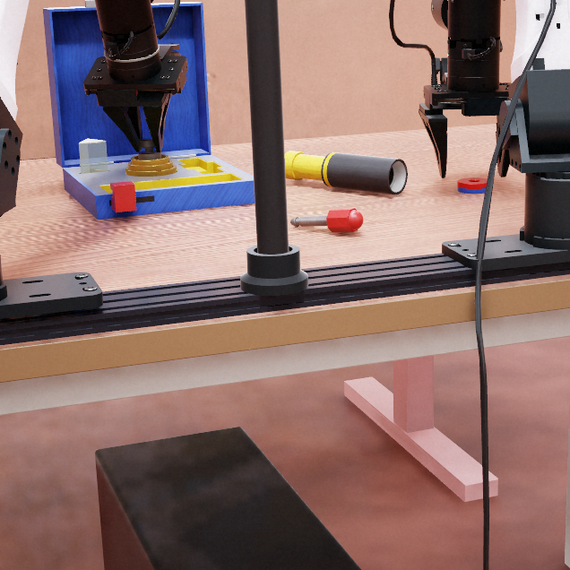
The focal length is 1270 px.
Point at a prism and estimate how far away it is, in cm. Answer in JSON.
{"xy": [96, 154], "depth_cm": 143.7}
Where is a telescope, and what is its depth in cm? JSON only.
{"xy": [332, 164], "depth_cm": 143.6}
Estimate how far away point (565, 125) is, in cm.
106.3
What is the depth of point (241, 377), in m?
1.040
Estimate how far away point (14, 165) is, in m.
0.926
